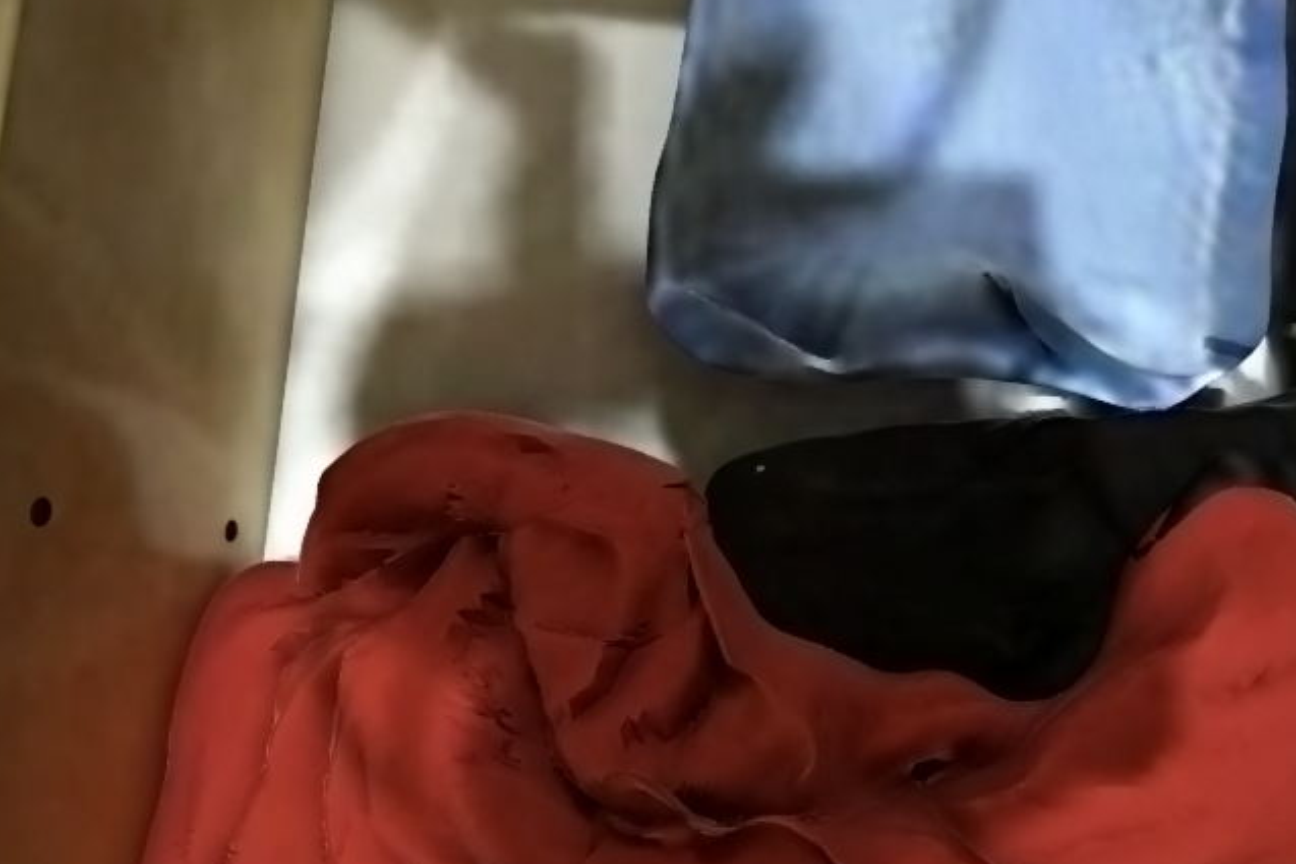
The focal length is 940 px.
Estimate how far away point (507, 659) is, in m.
0.247
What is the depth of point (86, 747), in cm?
23.3
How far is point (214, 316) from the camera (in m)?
0.277
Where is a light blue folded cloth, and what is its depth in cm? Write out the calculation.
Location: (1044, 120)
Edges: (683, 52), (1287, 105)
Apparent span = √((1287 − 683)² + (105 − 52)²) = 606 px
Real span ≈ 20.5 cm
Depth = focal length × real span ÷ apparent span = 940 × 20.5 ÷ 606 = 31.8 cm
